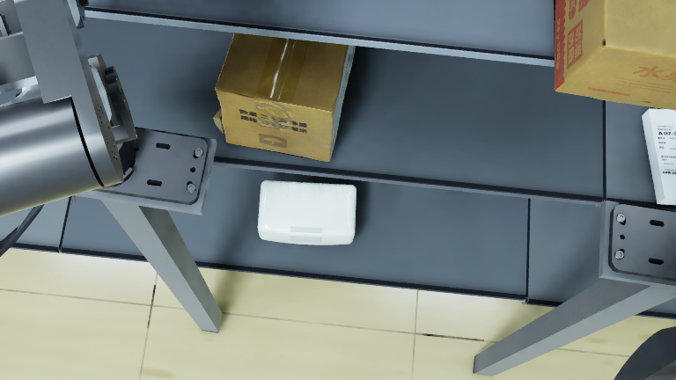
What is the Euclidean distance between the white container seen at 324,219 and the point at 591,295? about 0.67 m
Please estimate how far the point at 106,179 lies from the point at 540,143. about 1.01 m
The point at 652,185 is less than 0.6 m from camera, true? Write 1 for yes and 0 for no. 0
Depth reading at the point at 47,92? about 0.47 m
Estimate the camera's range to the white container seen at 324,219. about 1.67 m
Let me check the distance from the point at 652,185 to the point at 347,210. about 0.59 m
